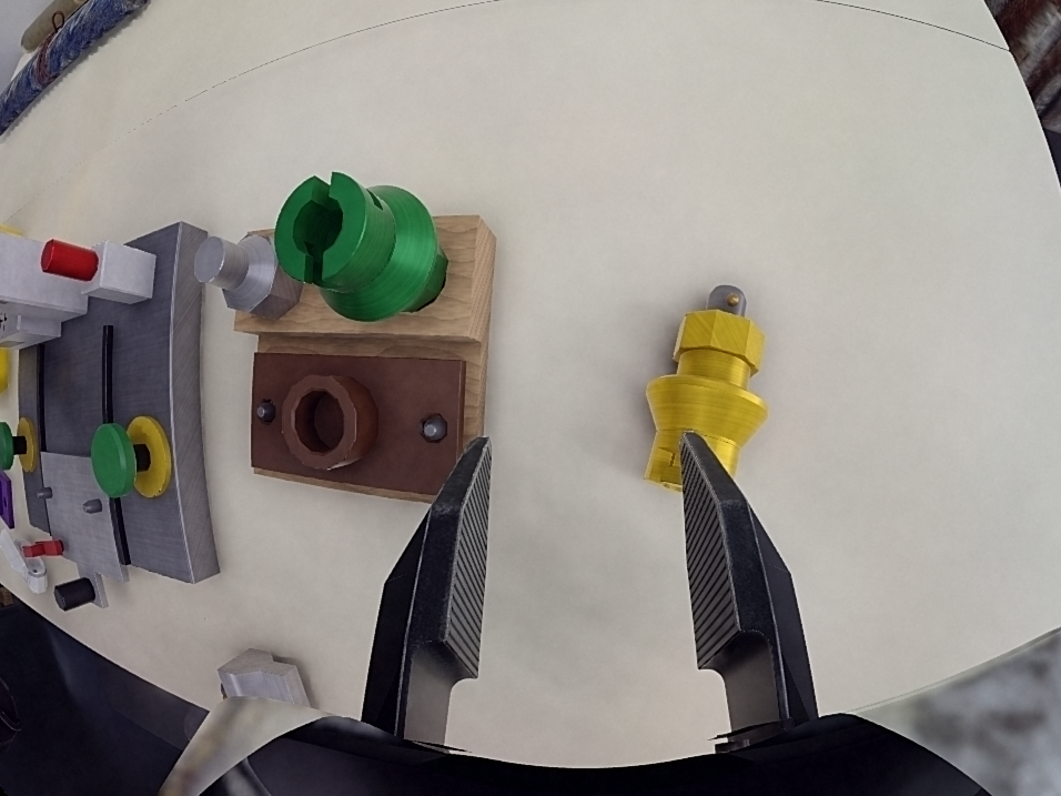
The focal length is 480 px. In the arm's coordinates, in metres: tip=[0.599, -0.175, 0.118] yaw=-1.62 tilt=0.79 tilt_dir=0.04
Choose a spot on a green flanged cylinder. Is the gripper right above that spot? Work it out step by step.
Green flanged cylinder: pixel (370, 273)
Spot straight below the gripper: (592, 427)
Gap right in the picture: about -0.056 m
Gap up in the picture: about 0.045 m
Picture right, in the arm's axes = (cos(yaw), sin(yaw)) = (cos(-1.62), sin(-1.62)) = (-0.049, -0.999)
Picture up, in the arm's axes = (-sin(yaw), cos(yaw)) = (0.999, -0.049)
Move = gap right * picture right + gap up * picture up = -0.056 * (-0.049, -0.999) + 0.045 * (0.999, -0.049) = (0.048, 0.054) m
Target = tip + move = (0.599, -0.175) + (0.048, 0.054) = (0.647, -0.121) m
Length of the move = sqrt(0.048^2 + 0.054^2) = 0.072 m
Lined up (within 0.02 m)? 0.072 >= 0.02, so no
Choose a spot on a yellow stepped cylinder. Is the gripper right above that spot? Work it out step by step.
Yellow stepped cylinder: pixel (697, 399)
Spot straight below the gripper: (592, 427)
Gap right in the picture: about 0.035 m
Gap up in the picture: about 0.011 m
Picture right, in the arm's axes = (cos(yaw), sin(yaw)) = (cos(-1.62), sin(-1.62)) = (-0.049, -0.999)
Picture up, in the arm's axes = (-sin(yaw), cos(yaw)) = (0.999, -0.049)
Move = gap right * picture right + gap up * picture up = 0.035 * (-0.049, -0.999) + 0.011 * (0.999, -0.049) = (0.009, -0.036) m
Target = tip + move = (0.599, -0.175) + (0.009, -0.036) = (0.608, -0.211) m
Length of the move = sqrt(0.009^2 + (-0.036)^2) = 0.037 m
Lined up (within 0.02 m)? 0.037 >= 0.02, so no
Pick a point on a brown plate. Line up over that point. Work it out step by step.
Brown plate: pixel (373, 420)
Spot straight below the gripper: (592, 427)
Gap right in the picture: about -0.082 m
Gap up in the picture: about 0.003 m
Picture right, in the arm's axes = (cos(yaw), sin(yaw)) = (cos(-1.62), sin(-1.62)) = (-0.049, -0.999)
Picture up, in the arm's axes = (-sin(yaw), cos(yaw)) = (0.999, -0.049)
Move = gap right * picture right + gap up * picture up = -0.082 * (-0.049, -0.999) + 0.003 * (0.999, -0.049) = (0.007, 0.082) m
Target = tip + move = (0.599, -0.175) + (0.007, 0.082) = (0.606, -0.093) m
Length of the move = sqrt(0.007^2 + 0.082^2) = 0.082 m
Lined up already (within 0.02 m)? 0.082 >= 0.02, so no
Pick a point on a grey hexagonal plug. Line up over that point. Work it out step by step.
Grey hexagonal plug: pixel (246, 272)
Spot straight below the gripper: (592, 427)
Gap right in the picture: about -0.120 m
Gap up in the picture: about 0.055 m
Picture right, in the arm's axes = (cos(yaw), sin(yaw)) = (cos(-1.62), sin(-1.62)) = (-0.049, -0.999)
Picture up, in the arm's axes = (-sin(yaw), cos(yaw)) = (0.999, -0.049)
Move = gap right * picture right + gap up * picture up = -0.120 * (-0.049, -0.999) + 0.055 * (0.999, -0.049) = (0.061, 0.117) m
Target = tip + move = (0.599, -0.175) + (0.061, 0.117) = (0.660, -0.058) m
Length of the move = sqrt(0.061^2 + 0.117^2) = 0.132 m
Lined up already (within 0.02 m)? 0.132 >= 0.02, so no
